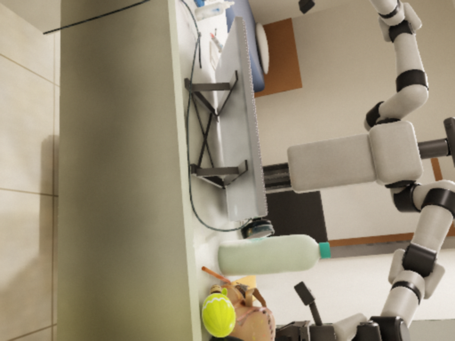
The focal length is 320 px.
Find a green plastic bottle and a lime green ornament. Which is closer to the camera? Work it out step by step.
Green plastic bottle: at (275, 254), depth ≈ 60.1 cm
Lime green ornament: at (220, 321), depth ≈ 48.3 cm
Depths: 48.3 < 60.1
Closer: lime green ornament
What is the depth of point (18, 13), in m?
1.156
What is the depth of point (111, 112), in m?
0.663
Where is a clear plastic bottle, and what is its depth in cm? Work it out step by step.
Pixel: (216, 9)
Endpoints: (195, 15), (222, 7)
Span in pixels = sqrt((222 - 195)^2 + (15 - 7)^2) = 28 px
Actual span ≈ 6.5 cm
Distance from the camera = focal length * actual span / span in pixels = 320 * 6.5 / 28 = 74.3 cm
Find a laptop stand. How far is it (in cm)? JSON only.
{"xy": [196, 169], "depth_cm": 57.7}
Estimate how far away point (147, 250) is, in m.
0.586
